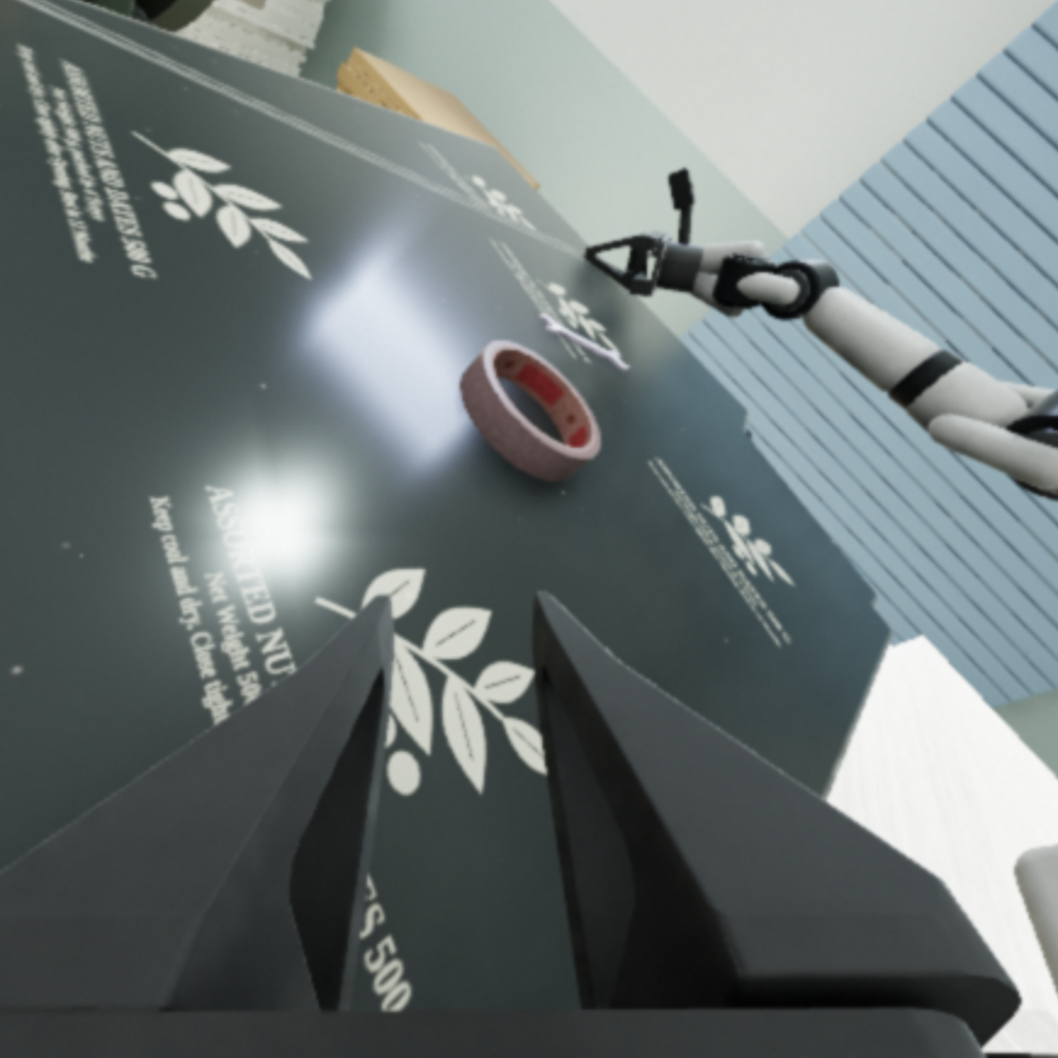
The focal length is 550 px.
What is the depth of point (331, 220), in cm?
36.1
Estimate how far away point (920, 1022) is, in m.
0.033
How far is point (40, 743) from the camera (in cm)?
12.3
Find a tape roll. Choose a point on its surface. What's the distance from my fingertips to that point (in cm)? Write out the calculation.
Where the fingertips would meet: at (463, 619), depth ≈ 11.6 cm
Tape roll: at (536, 375), depth ≈ 37.2 cm
Ahead = object depth - fingertip depth = 37.2 - 11.6 = 25.6 cm
Right of the fingertips ≈ 5.0 cm
Down from the fingertips ≈ -9.7 cm
Straight-line distance = √(ahead² + right² + down²) = √(25.6² + 5.0² + (-9.7)²) = 27.8 cm
